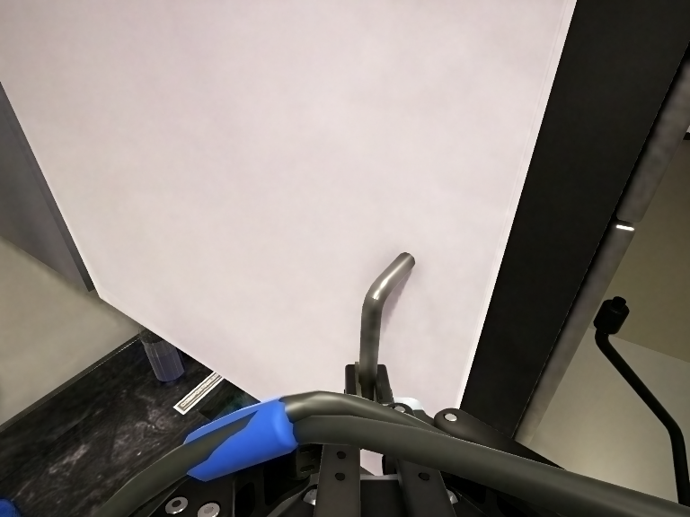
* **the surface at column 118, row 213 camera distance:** 303 mm
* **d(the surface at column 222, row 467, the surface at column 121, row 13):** 217 mm
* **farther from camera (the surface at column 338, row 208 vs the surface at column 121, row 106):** the surface at column 121, row 106
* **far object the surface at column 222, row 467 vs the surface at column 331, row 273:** the surface at column 331, row 273
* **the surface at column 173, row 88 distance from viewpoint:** 197 mm
